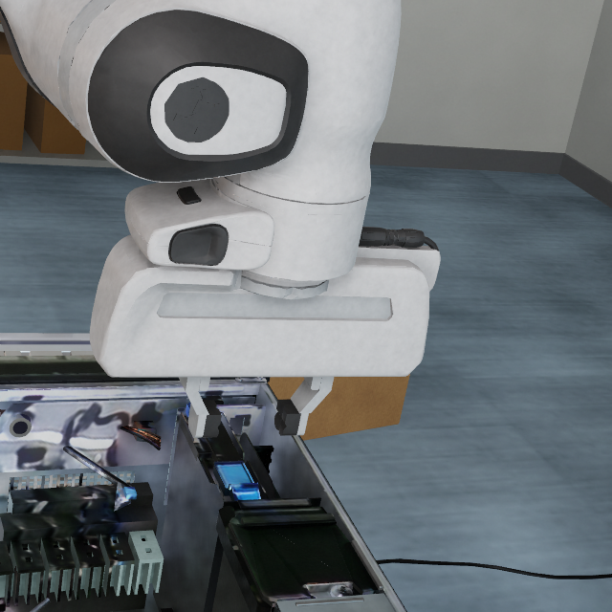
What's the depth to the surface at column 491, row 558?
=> The surface at column 491, row 558 lies at roughly 254.9 centimeters from the camera.
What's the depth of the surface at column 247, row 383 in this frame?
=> The camera sees the surface at column 247, row 383 at a depth of 88.8 centimeters.
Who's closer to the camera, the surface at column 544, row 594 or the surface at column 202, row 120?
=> In the comparison between the surface at column 544, row 594 and the surface at column 202, row 120, the closer to the camera is the surface at column 202, row 120.
